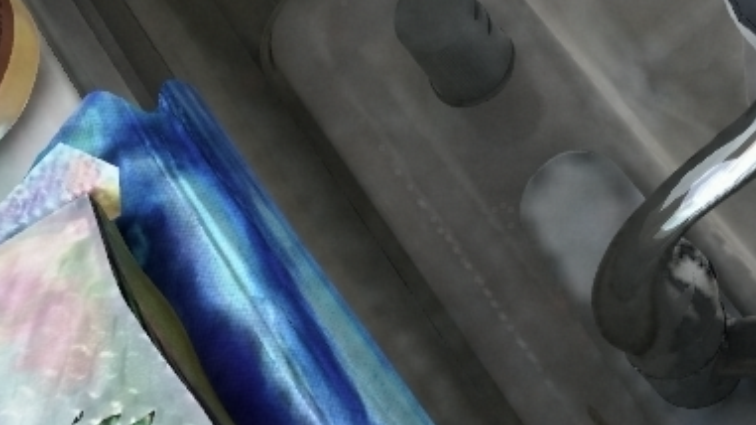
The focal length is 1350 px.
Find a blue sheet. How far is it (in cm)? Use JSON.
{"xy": [270, 336], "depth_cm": 36.5}
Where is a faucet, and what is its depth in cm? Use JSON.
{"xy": [677, 304], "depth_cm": 48.4}
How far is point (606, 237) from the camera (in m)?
0.617
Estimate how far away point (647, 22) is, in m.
0.821
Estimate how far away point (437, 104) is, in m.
0.679
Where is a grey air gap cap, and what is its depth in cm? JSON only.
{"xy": [463, 66], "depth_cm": 64.0}
